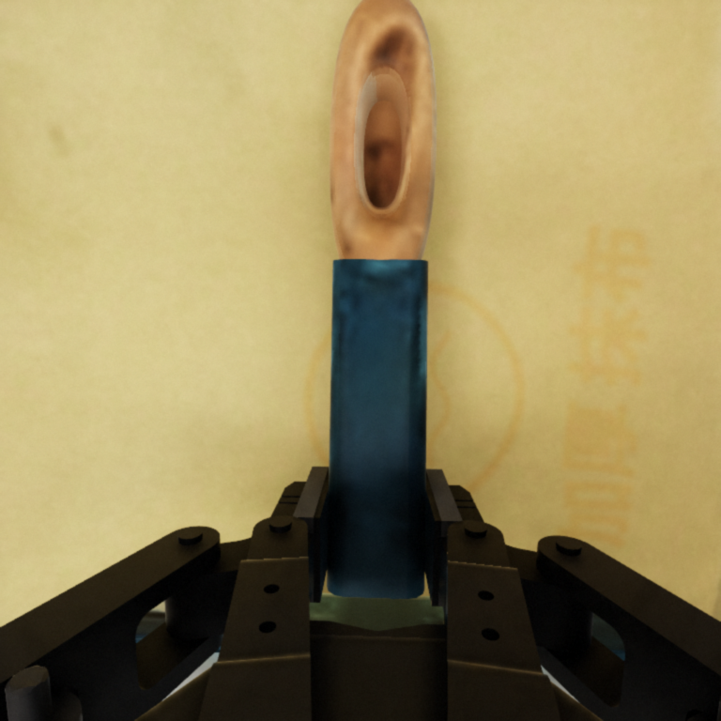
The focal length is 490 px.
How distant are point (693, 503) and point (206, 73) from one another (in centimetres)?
20.5

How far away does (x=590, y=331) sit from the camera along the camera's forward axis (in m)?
0.16

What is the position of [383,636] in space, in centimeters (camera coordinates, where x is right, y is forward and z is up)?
(0.4, 7.9, -4.4)

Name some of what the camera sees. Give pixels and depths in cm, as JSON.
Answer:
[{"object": "lint roller", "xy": [394, 314], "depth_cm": 13.2}]

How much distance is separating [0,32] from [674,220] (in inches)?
8.33

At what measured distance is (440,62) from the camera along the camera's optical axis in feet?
0.48

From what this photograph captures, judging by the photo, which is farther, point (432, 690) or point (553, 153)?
point (553, 153)

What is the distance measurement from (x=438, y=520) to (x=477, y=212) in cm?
9.3

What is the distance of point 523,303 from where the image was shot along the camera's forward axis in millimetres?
157

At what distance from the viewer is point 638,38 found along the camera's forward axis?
0.14m

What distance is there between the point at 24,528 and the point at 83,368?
5.8cm

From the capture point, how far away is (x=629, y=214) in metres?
0.15

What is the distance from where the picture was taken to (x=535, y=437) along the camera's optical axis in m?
0.16

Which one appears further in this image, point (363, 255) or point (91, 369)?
point (91, 369)

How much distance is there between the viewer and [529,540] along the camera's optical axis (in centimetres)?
16.1

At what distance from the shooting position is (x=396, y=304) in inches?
5.19

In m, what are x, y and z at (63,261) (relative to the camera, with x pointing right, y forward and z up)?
(-0.095, 0.157, 0.032)

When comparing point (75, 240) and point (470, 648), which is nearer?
point (470, 648)
